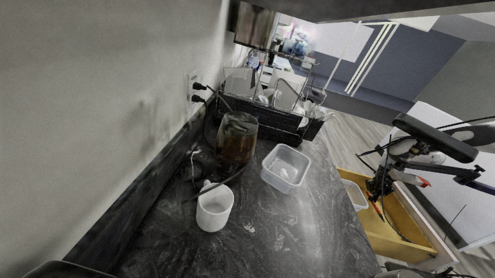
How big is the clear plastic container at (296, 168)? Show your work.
Physical size ~ 13.7 cm
Edges: (265, 157), (303, 179)
Size in the image = sqrt((303 - 265)**2 + (179 - 157)**2) = 44 px
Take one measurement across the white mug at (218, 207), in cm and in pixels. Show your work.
Physical size ~ 7.1 cm
Edges: (197, 206), (231, 209)
Size in the image = sqrt((231 - 197)**2 + (209 - 206)**2) = 34 px
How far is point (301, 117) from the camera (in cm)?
66.9
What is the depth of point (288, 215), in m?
0.47
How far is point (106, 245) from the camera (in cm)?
27.0
